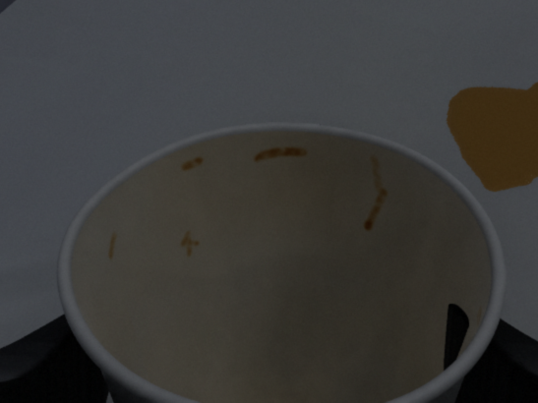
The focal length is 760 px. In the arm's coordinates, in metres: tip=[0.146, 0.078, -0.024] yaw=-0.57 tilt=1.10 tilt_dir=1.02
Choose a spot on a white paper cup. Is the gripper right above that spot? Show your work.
White paper cup: at (202, 269)
Spot straight below the gripper: below the picture
Error right in the picture ≈ -0.021 m
Error up in the picture ≈ 0.021 m
Picture right, in the arm's axes = (cos(yaw), sin(yaw)) = (cos(-0.57), sin(-0.57)) = (0.842, -0.540)
Picture up, in the arm's axes = (-sin(yaw), cos(yaw)) = (0.540, 0.842)
Move = error right × picture right + error up × picture up = -0.021 × (0.842, -0.540) + 0.021 × (0.540, 0.842) = (-0.006, 0.029) m
Target = tip + move = (0.146, 0.078) + (-0.006, 0.029) = (0.140, 0.107) m
Length of the move = √((-0.006)² + 0.029²) = 0.030 m
Lined up (within 0.02 m)? 0.030 ≥ 0.02, so no
